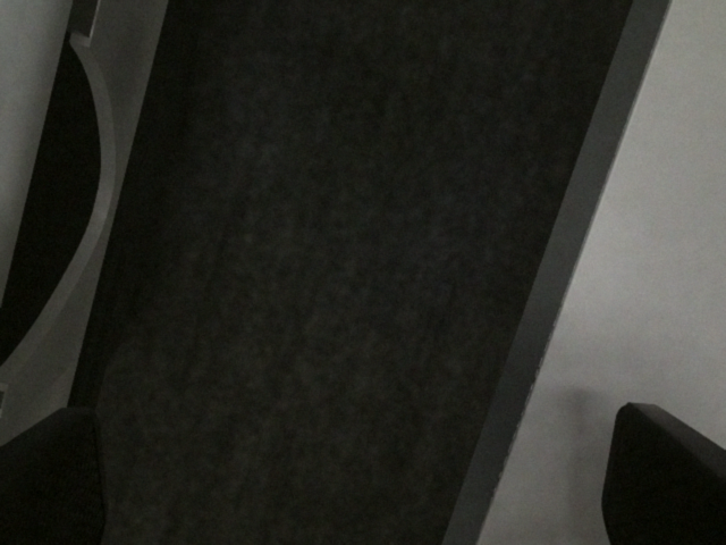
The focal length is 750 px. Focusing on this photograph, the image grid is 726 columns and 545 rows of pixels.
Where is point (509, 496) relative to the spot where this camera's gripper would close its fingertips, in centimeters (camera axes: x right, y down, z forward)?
(3.0, 1.4, 2.2)

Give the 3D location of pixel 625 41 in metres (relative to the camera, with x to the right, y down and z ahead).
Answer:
(0.053, -0.046, 0.150)

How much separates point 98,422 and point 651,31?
120mm

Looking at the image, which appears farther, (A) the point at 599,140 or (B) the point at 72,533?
(A) the point at 599,140

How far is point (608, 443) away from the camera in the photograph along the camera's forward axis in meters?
0.15

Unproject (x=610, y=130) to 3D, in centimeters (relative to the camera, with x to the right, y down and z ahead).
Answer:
(4.8, -2.7, 14.4)

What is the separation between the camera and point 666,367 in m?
0.15

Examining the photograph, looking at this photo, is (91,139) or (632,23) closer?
(632,23)

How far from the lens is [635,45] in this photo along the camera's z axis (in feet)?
0.47

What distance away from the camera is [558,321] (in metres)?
0.14

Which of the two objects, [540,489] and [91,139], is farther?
[91,139]

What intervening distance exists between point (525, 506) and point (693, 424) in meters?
0.04

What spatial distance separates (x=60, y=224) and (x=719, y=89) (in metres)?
0.36

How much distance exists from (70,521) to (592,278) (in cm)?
9.8

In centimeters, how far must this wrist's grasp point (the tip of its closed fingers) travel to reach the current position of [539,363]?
4.2

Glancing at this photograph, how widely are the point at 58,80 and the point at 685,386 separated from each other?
30.4cm

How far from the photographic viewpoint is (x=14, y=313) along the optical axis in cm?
37.5

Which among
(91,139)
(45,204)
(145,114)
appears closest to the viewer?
(45,204)

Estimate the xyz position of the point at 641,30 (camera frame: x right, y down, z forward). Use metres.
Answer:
(0.054, -0.047, 0.144)

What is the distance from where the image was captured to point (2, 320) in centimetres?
36.0

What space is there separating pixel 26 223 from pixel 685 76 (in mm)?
309

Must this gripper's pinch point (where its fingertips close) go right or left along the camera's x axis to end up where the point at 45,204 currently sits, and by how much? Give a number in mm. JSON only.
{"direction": "left", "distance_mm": 159}

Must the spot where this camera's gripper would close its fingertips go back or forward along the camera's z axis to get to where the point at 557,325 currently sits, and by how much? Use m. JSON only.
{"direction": "forward", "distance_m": 0.018}

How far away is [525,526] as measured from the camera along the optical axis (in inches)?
5.82

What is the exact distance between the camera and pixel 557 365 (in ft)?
0.47

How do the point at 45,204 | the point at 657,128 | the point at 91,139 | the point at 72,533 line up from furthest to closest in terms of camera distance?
the point at 91,139 > the point at 45,204 > the point at 657,128 > the point at 72,533

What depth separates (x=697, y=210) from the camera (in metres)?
0.14
